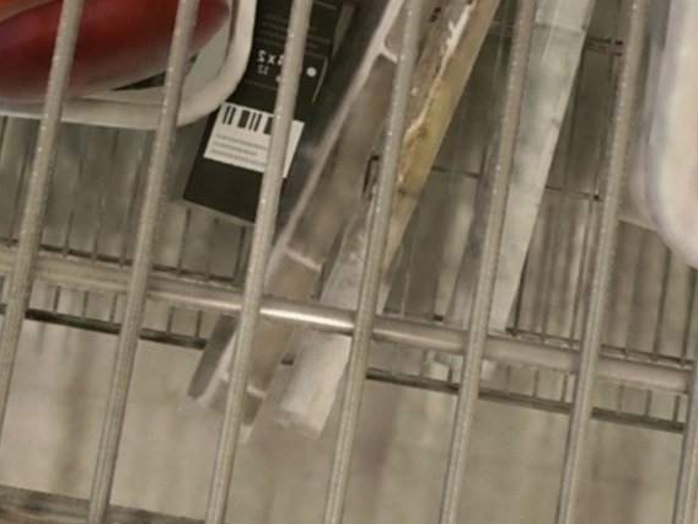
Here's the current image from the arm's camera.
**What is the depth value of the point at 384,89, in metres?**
0.740

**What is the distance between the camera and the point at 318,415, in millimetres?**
749

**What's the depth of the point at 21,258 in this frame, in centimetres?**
18.7

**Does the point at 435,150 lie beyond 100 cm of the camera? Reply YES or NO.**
NO

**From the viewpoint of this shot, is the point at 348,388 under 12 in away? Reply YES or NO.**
YES

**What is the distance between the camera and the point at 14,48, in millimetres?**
535

